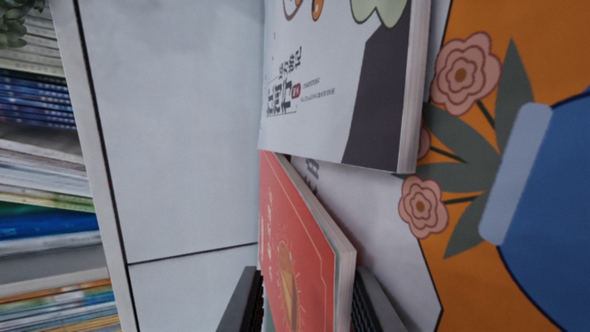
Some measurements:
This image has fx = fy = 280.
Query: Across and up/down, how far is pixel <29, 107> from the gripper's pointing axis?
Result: Left 11.8 in; up 3.2 in
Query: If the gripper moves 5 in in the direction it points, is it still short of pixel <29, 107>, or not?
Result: Yes
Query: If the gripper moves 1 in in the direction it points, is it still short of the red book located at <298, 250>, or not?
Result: Yes
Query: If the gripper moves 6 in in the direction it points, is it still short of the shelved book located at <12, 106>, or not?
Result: Yes
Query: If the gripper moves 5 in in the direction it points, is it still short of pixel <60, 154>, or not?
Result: Yes
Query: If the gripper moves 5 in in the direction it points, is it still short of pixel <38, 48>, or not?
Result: Yes
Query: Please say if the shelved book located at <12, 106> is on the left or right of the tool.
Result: left
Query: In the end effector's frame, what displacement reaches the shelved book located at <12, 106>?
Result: Left 12.3 in; up 3.2 in; forward 8.2 in
